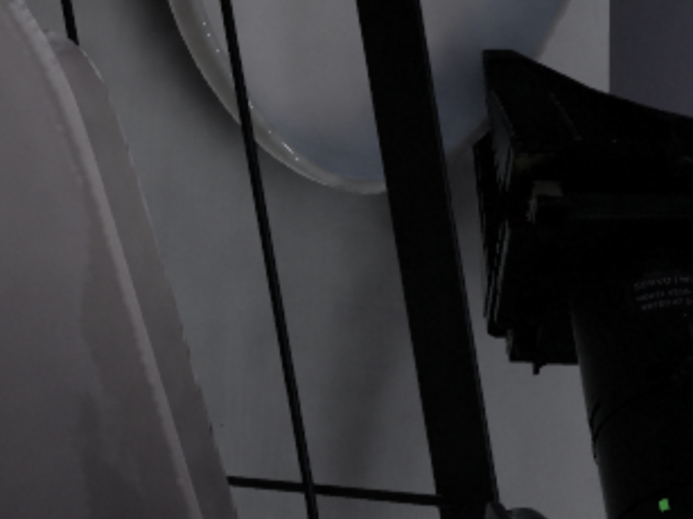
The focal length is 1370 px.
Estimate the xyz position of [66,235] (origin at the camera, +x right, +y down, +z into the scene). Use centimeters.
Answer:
(-2.3, -0.2, 11.2)

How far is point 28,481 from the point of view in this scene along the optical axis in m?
0.10

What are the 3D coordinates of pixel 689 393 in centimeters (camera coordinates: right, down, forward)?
(9.7, 3.8, 39.9)

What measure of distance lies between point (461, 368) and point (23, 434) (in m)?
0.19

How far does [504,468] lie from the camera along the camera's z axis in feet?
1.86

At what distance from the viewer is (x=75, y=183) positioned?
4.67 inches

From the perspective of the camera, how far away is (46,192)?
4.32 inches

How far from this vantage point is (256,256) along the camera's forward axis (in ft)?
1.51

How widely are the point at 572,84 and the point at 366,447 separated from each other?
0.492 ft

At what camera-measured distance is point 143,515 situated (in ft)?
0.38

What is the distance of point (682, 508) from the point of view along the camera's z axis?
14.84 inches

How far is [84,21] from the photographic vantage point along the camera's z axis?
0.41 m

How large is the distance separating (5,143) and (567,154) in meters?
0.35

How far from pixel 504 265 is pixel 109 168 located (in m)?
0.33

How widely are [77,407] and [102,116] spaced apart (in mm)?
38

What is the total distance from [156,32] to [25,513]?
0.35m

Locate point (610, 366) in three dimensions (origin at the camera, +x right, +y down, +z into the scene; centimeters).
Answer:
(7.9, 3.2, 42.1)

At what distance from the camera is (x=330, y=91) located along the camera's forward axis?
1.567 feet
